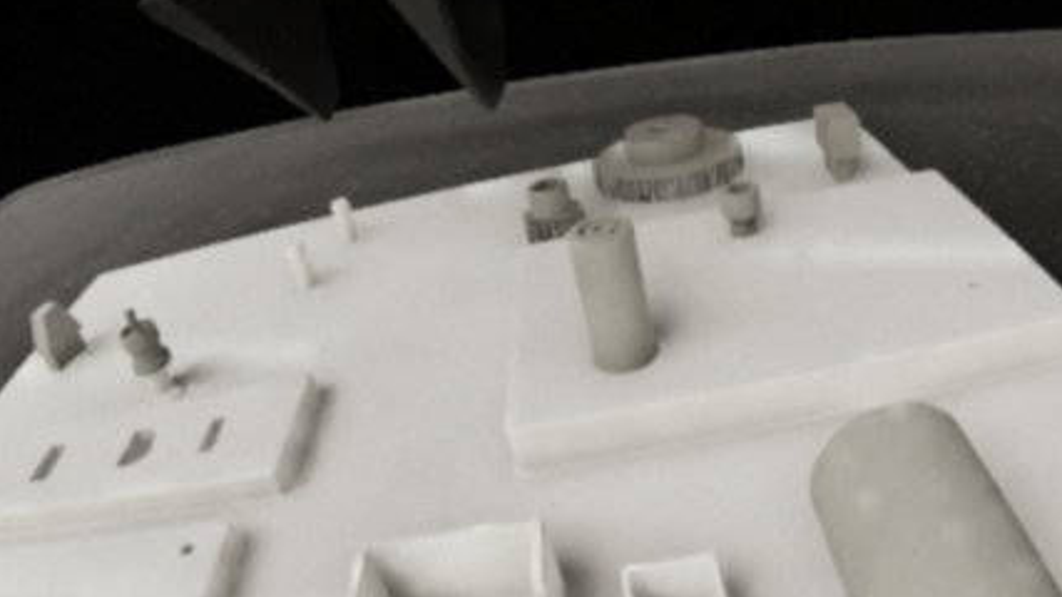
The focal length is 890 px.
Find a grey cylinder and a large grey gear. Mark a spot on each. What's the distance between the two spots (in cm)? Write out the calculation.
Grey cylinder: at (605, 245), depth ≈ 20.4 cm
Large grey gear: at (655, 165), depth ≈ 35.1 cm
Difference across the image ≈ 5.0 cm
Depth difference = 35.1 − 20.4 = 14.7 cm
Straight-line distance = √(difference across the image² + depth difference²) = √(5.0² + 14.7²) = 15.5 cm
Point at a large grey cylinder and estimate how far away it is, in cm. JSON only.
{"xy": [921, 521], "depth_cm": 13.3}
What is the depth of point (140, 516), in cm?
22.5
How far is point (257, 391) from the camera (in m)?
0.26
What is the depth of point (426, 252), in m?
0.35
